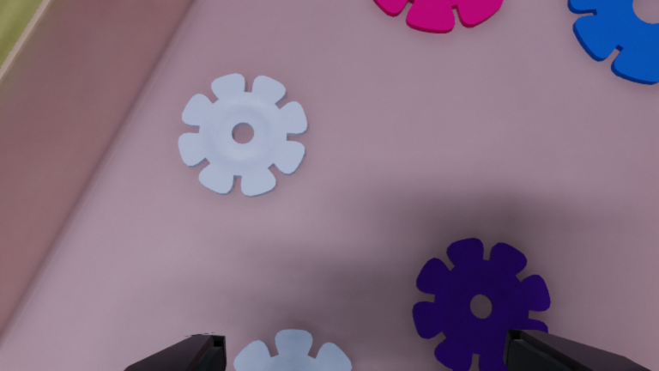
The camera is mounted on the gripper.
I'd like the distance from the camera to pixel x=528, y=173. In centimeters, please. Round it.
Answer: That's 16 centimeters.
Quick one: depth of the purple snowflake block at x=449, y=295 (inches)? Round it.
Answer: The camera is 6 inches from the purple snowflake block at x=449, y=295.
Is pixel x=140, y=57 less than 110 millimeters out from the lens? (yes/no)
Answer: no
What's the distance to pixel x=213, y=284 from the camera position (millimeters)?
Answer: About 149 millimeters.
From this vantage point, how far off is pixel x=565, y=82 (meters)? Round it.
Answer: Depth: 0.16 meters.
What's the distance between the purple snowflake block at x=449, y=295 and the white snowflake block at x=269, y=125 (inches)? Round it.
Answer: It comes to 2 inches.
